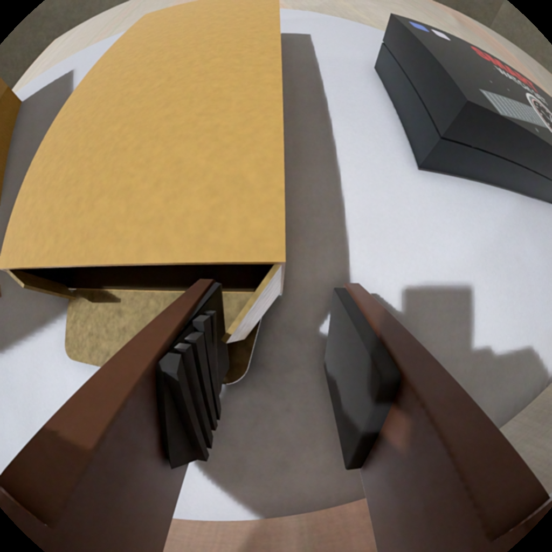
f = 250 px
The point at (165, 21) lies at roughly 3.2 inches from the camera.
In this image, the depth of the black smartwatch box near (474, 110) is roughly 2.2 inches.
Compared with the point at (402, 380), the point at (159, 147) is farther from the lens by 1.0 inches.
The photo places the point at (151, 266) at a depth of 3.4 inches.
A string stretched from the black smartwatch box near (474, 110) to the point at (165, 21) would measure 6.6 inches.
